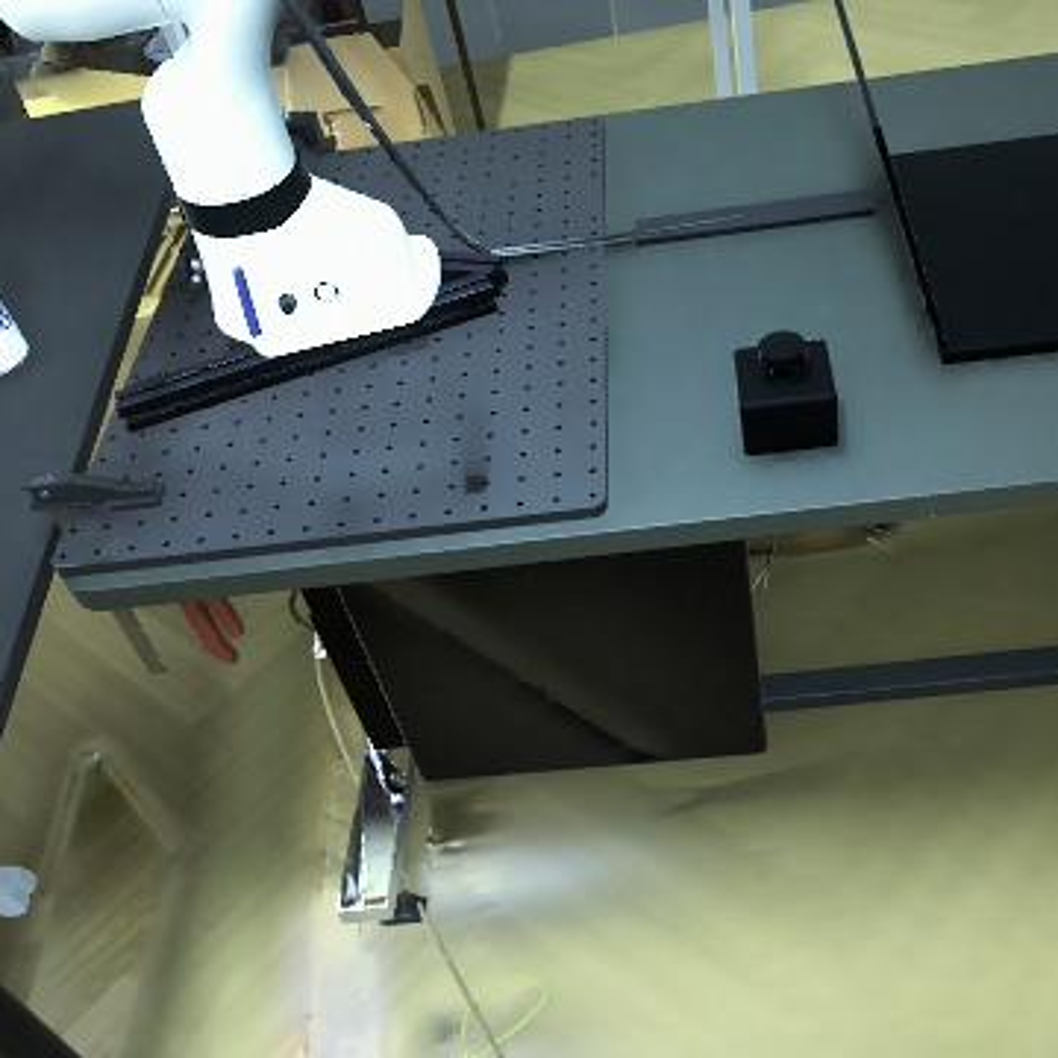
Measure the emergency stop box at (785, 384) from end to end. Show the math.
True size ~ 9.9 cm
Edges: (779, 332), (793, 452)
Size in pixels = sqrt((793 - 779)**2 + (452 - 332)**2) = 121 px
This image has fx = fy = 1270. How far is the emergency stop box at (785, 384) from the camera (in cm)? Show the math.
Distance from the camera = focal length * true size / size in pixels = 1270 * 9.9 / 121 = 103.9 cm
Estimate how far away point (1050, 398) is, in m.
1.061
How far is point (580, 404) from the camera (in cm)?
111.5
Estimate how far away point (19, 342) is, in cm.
130.0
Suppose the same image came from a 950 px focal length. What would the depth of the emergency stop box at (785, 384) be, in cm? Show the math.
Distance from the camera = focal length * true size / size in pixels = 950 * 9.9 / 121 = 77.7 cm
